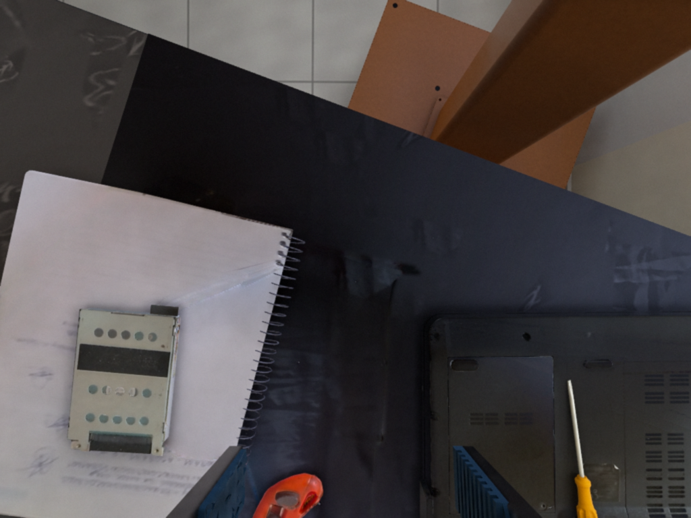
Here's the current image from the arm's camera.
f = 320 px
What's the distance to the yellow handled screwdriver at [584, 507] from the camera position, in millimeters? 250 millimeters
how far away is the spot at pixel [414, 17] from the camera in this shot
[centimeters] 77.4 centimeters
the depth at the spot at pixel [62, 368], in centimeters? 26.3 centimeters
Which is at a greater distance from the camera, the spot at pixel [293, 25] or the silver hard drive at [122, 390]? the spot at pixel [293, 25]
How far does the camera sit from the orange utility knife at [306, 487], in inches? 11.2 inches
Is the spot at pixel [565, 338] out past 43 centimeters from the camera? nope
